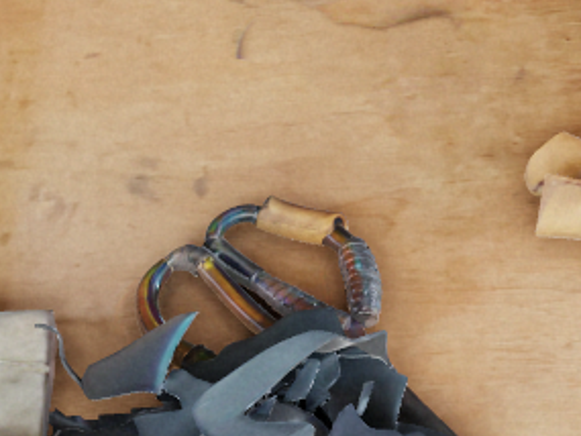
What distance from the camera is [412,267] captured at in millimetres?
1254

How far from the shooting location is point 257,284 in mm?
1240

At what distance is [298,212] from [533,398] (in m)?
0.158

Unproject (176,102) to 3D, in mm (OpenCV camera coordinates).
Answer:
(-59, -60, 1356)

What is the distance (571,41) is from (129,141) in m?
0.239

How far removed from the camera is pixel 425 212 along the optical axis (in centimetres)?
128.1

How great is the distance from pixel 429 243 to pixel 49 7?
284mm

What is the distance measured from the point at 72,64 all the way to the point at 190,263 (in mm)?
183

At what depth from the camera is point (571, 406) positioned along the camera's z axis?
1180 millimetres

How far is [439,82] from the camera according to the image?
1.352 meters

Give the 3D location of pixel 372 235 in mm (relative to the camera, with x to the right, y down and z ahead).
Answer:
(40, 8, 1272)

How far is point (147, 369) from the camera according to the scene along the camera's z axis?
1.182 meters

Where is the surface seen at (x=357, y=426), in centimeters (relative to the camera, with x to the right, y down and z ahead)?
(3.0, 9.2, 113.8)

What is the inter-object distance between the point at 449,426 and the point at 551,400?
0.049 metres

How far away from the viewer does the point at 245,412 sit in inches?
43.88

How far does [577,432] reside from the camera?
1.168 m

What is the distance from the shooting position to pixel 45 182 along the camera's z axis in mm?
1319
